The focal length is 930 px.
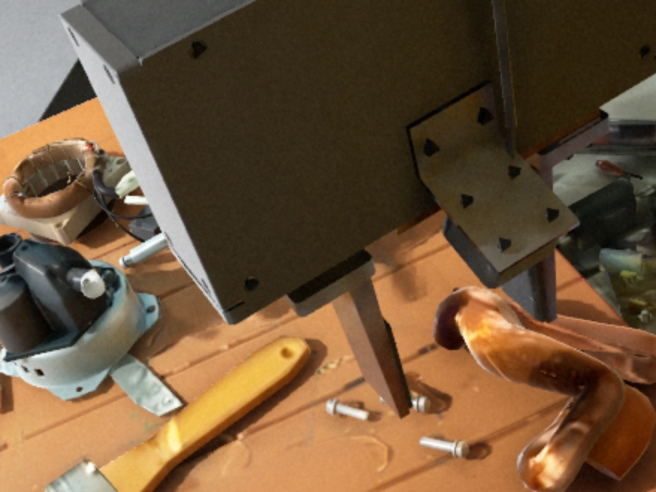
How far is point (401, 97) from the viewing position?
9.56 inches

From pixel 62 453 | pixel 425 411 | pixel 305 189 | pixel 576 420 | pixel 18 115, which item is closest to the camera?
pixel 305 189

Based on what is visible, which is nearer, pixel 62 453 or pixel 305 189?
pixel 305 189

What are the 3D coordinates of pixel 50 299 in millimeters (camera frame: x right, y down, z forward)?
(-133, 26, 440)

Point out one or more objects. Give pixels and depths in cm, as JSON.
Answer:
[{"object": "copper wound stator", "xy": [48, 181], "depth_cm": 58.6}, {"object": "motor housing", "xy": [41, 313], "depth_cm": 45.1}]

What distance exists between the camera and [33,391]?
472 millimetres

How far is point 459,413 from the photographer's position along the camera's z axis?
15.79 inches

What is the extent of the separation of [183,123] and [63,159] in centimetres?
39.2

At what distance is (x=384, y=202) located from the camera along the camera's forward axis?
0.258 metres

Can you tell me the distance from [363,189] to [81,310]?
0.240m

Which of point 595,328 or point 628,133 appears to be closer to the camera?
point 595,328

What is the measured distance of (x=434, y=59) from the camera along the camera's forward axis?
242mm

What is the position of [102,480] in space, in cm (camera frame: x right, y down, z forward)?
(-9.9, 10.3, 40.4)

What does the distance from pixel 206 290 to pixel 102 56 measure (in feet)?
0.247

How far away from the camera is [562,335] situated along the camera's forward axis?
1.283ft

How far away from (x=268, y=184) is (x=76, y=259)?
0.243 meters

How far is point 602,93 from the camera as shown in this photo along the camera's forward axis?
0.925 ft

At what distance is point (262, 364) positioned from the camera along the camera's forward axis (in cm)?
43.8
